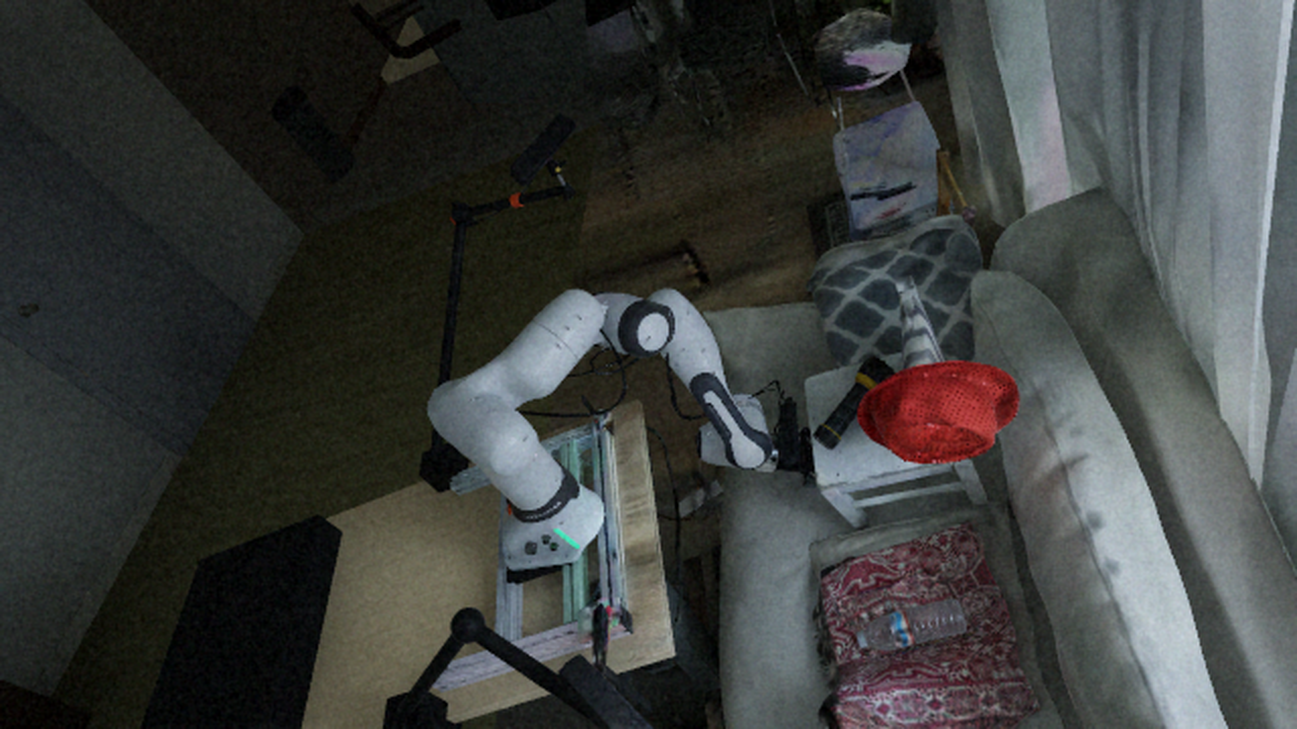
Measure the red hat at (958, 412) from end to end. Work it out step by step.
True size ~ 26.0 cm
Endpoints: (857, 412), (1016, 412)
Size in pixels = 1016 - 857 = 159 px
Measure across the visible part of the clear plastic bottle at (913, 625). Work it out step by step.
True size ~ 17.7 cm
Endpoints: (865, 638), (962, 614)
Size in pixels = sqrt((962 - 865)**2 + (638 - 614)**2) = 100 px
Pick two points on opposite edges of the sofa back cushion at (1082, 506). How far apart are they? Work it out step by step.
True size ~ 21.6 cm
Endpoints: (1018, 526), (1147, 486)
Size in pixels = sqrt((1147 - 1018)**2 + (526 - 486)**2) = 135 px
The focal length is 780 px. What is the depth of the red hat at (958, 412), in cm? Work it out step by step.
Distance = focal length * true size / size in pixels = 780 * 26.0 / 159 = 127.5 cm
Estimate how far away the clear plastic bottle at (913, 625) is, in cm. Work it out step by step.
Distance = focal length * true size / size in pixels = 780 * 17.7 / 100 = 138.1 cm
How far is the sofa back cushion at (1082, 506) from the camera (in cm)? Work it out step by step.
Distance = focal length * true size / size in pixels = 780 * 21.6 / 135 = 124.8 cm
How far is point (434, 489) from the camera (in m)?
1.831
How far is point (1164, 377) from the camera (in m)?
1.349
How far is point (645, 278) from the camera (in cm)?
340.9
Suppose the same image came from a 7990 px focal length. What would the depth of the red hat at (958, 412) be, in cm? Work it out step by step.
Distance = focal length * true size / size in pixels = 7990 * 26.0 / 159 = 1306.5 cm
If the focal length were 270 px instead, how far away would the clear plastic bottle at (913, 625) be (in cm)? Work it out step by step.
Distance = focal length * true size / size in pixels = 270 * 17.7 / 100 = 47.8 cm
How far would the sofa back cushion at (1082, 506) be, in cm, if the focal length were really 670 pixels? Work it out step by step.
Distance = focal length * true size / size in pixels = 670 * 21.6 / 135 = 107.2 cm
